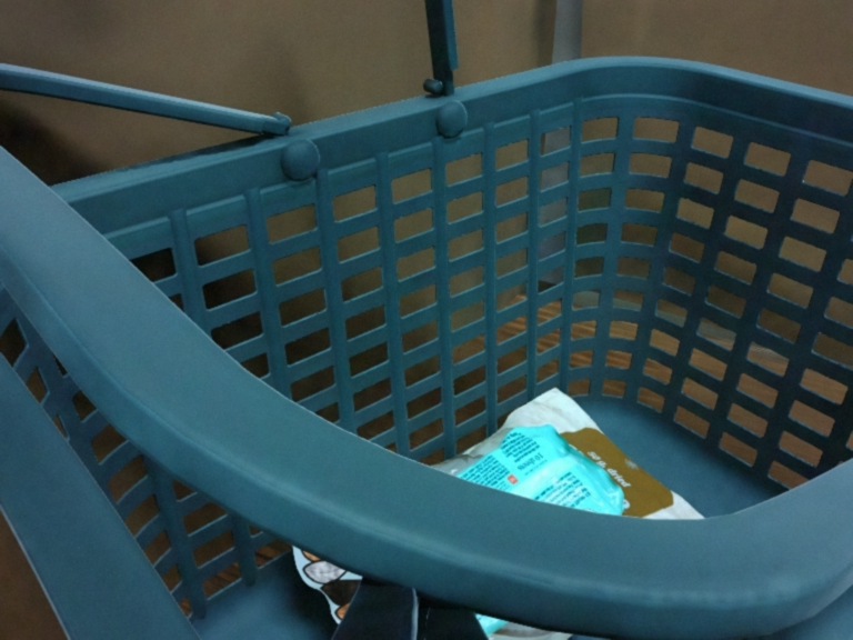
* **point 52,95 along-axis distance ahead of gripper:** 231 millimetres.
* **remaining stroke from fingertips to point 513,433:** 316 millimetres.
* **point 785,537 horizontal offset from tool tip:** Right by 51 millimetres.
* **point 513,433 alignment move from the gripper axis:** Right by 64 millimetres / down by 193 millimetres.
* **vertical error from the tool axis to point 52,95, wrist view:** Up by 16 millimetres.
